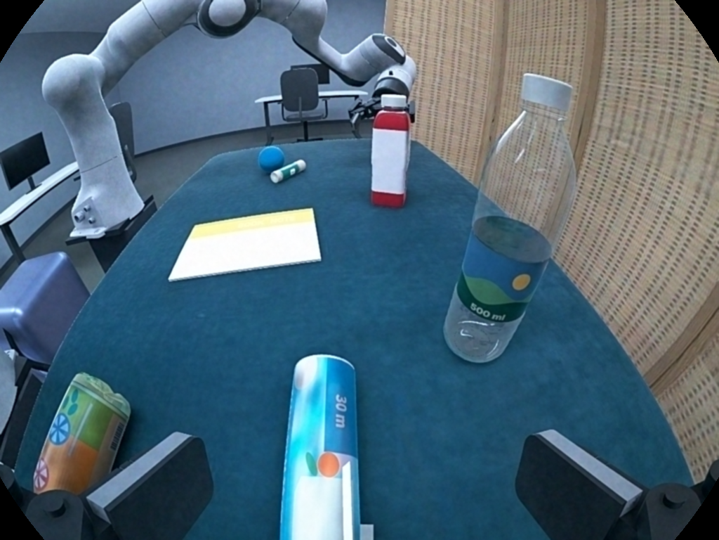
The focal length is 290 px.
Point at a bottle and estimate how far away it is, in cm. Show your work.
Position in the image: (387, 189)
Edges: (371, 155), (409, 157)
Span in the image = √((409 - 371)² + (157 - 155)²) = 38 px
Actual span ≈ 6.1 cm
Distance = focal length · actual span / span in the image = 290 · 6.1 / 38 = 46.6 cm
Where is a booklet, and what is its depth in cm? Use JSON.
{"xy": [293, 238], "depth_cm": 40.0}
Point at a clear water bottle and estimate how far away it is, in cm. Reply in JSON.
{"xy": [485, 298], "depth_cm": 19.2}
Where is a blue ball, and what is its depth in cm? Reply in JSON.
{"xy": [273, 155], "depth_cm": 60.1}
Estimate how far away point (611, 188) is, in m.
0.43
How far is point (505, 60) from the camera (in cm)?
74.9
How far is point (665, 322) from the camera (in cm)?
29.9
